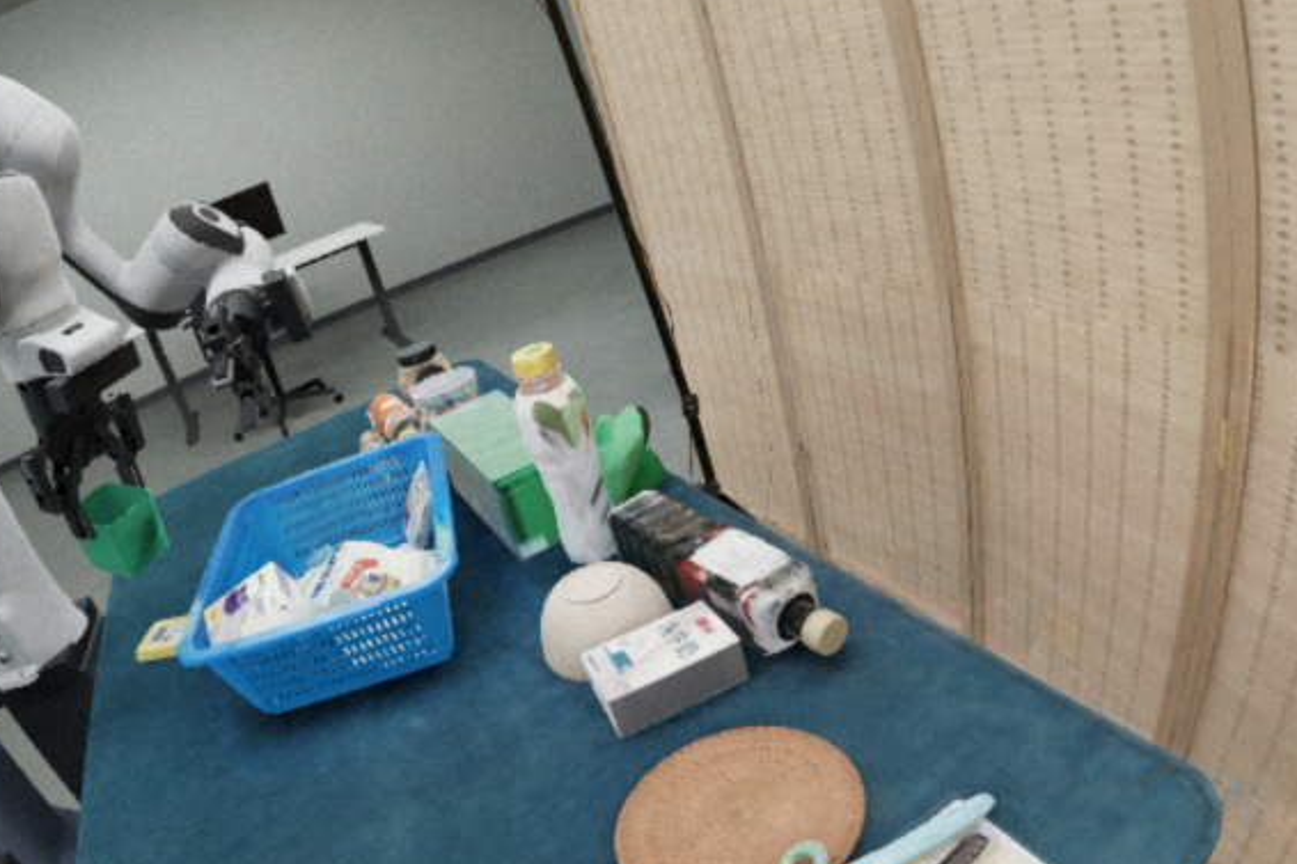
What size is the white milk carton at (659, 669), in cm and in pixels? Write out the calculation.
Real size ≈ 10.7 cm
Opposite edges: (598, 697), (735, 636)
Size in pixels = √((735 − 598)² + (697 − 636)²) = 150 px
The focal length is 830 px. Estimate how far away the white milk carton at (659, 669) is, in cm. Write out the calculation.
Distance from the camera = focal length × real size ÷ size in pixels = 830 × 10.7 ÷ 150 = 59.2 cm
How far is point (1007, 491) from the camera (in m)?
1.185
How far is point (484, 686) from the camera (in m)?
0.664
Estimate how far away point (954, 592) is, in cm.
142.3
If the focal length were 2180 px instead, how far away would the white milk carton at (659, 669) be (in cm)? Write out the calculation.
Distance from the camera = focal length × real size ÷ size in pixels = 2180 × 10.7 ÷ 150 = 155.5 cm
